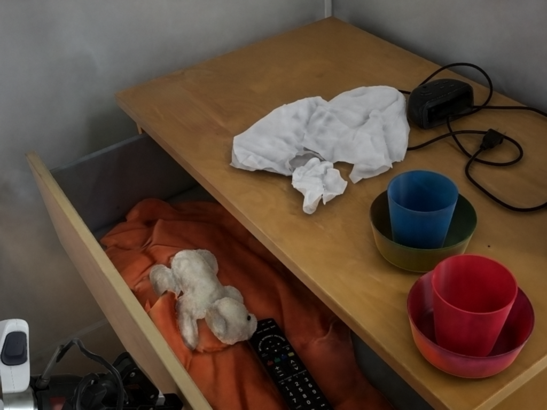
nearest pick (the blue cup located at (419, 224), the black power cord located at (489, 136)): the blue cup
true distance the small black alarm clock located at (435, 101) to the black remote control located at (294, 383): 0.450 metres
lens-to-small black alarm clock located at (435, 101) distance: 0.940 metres
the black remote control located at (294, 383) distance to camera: 0.850 metres
